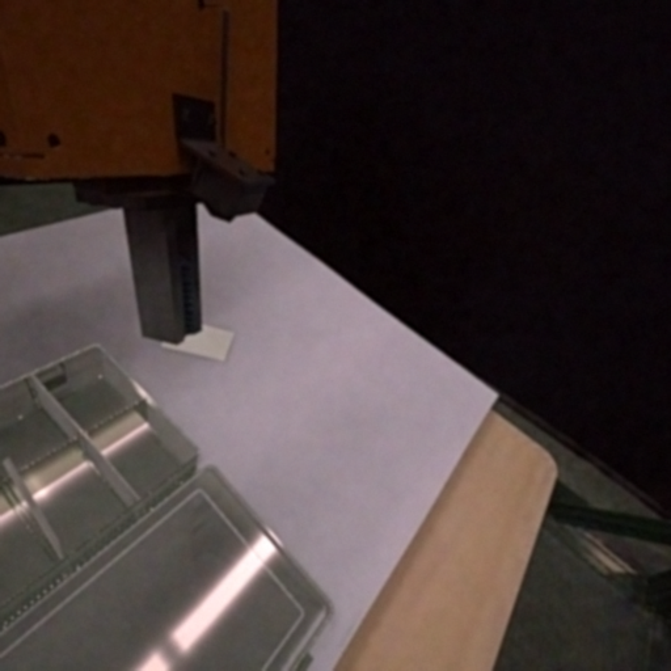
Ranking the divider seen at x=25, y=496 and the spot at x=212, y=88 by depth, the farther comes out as the divider seen at x=25, y=496.
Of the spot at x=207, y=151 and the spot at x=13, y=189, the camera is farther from the spot at x=13, y=189.
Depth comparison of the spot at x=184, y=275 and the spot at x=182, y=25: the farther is the spot at x=184, y=275.
